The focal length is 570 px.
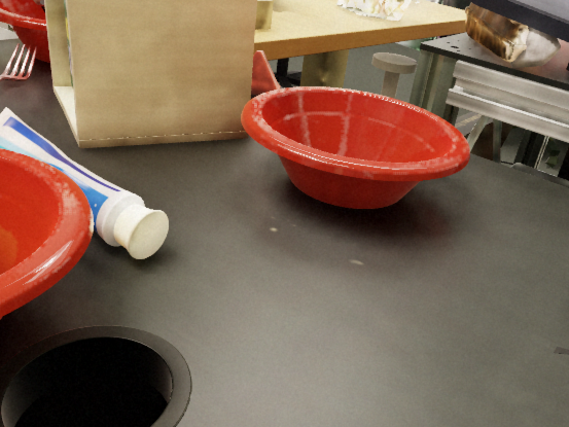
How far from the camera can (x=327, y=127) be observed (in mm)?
506

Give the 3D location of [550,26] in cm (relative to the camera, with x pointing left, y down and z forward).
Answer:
(-24.6, -17.2, 52.1)

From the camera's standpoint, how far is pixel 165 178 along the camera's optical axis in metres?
0.437

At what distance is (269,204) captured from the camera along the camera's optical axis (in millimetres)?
419

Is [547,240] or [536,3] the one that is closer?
[547,240]

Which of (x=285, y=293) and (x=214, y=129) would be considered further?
(x=214, y=129)

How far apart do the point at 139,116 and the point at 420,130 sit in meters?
0.231

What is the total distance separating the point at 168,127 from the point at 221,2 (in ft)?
0.354

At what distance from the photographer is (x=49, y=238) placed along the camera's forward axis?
0.841 ft

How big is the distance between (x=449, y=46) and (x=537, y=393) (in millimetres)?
432

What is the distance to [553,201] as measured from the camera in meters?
0.483

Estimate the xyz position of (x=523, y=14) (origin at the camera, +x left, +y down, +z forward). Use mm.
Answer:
(-225, -187, 536)

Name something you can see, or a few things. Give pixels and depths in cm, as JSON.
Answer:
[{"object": "empty red bowl", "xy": [390, 144], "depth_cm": 49.7}]

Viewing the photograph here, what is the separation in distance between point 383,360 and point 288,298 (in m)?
0.066

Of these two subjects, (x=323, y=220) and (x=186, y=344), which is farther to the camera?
(x=323, y=220)

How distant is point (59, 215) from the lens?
275 millimetres

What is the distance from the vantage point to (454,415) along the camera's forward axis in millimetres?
256

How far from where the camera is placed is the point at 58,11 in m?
0.533
